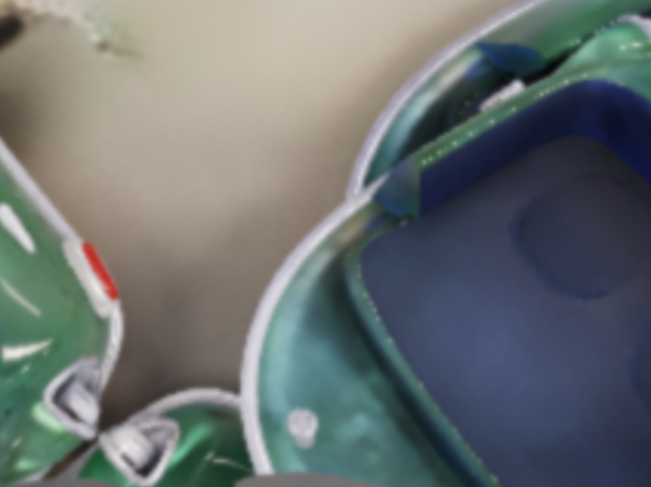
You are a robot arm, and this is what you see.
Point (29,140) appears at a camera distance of 36.8 centimetres.
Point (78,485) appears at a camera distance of 18.5 centimetres.
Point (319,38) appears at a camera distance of 38.1 centimetres.
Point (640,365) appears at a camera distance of 30.6 centimetres.
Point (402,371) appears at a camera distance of 30.5 centimetres.
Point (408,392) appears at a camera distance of 30.3 centimetres.
